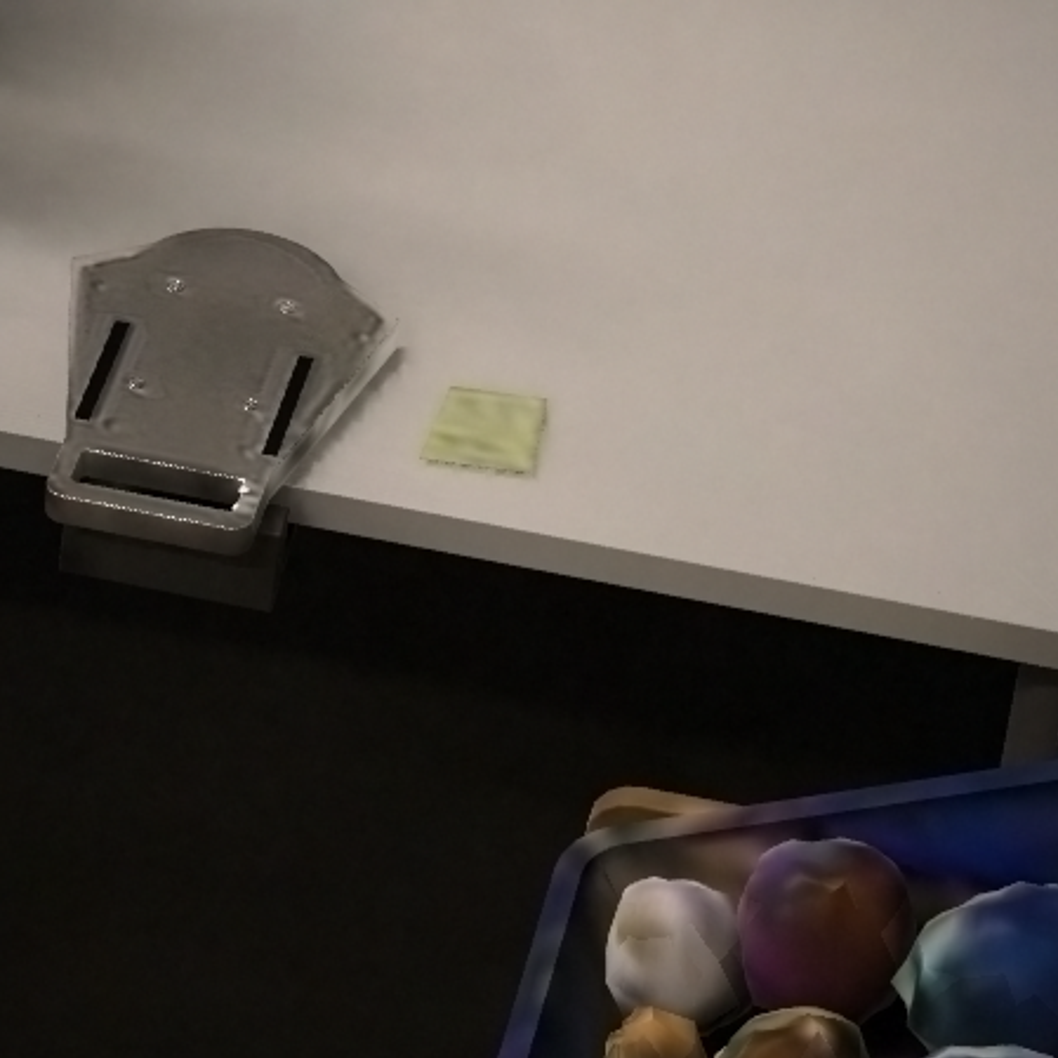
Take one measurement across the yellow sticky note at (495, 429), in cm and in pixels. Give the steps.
Physical size ≈ 6.1 cm
Edge pixels: (436, 421), (539, 436)
Size in pixels = √((539 − 436)² + (436 − 421)²) = 104 px
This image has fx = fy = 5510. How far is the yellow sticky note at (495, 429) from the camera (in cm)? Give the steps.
Distance = focal length × physical size / size in pixels = 5510 × 6.1 / 104 = 323.2 cm
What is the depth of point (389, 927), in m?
3.865
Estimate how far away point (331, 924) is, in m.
3.861
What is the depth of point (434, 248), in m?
3.383
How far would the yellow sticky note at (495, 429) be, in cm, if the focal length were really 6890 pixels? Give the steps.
Distance = focal length × physical size / size in pixels = 6890 × 6.1 / 104 = 404.1 cm
